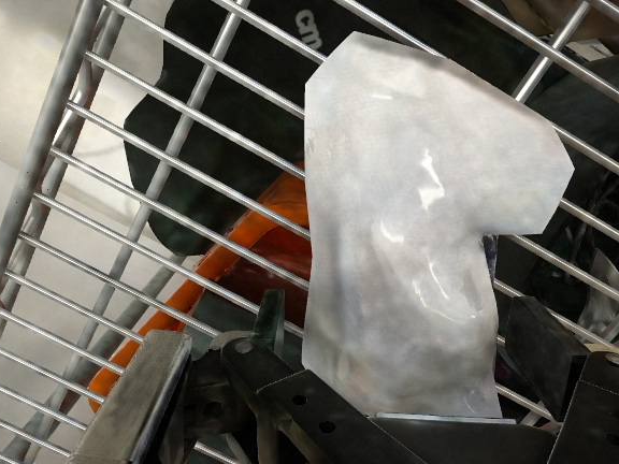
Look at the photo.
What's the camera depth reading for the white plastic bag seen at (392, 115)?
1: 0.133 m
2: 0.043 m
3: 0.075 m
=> 1: 0.133 m
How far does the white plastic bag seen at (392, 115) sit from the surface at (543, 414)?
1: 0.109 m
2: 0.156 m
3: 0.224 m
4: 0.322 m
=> 2: 0.156 m
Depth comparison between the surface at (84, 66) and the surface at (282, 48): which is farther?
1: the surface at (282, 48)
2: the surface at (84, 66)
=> 1: the surface at (282, 48)
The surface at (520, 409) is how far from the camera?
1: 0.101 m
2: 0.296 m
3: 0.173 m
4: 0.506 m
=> 2: 0.296 m
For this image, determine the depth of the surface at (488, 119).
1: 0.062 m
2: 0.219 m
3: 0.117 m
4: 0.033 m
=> 3: 0.117 m
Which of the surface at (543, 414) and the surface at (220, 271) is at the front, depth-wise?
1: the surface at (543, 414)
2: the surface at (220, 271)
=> 1: the surface at (543, 414)
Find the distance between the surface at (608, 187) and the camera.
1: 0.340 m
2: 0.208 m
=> 1: 0.340 m
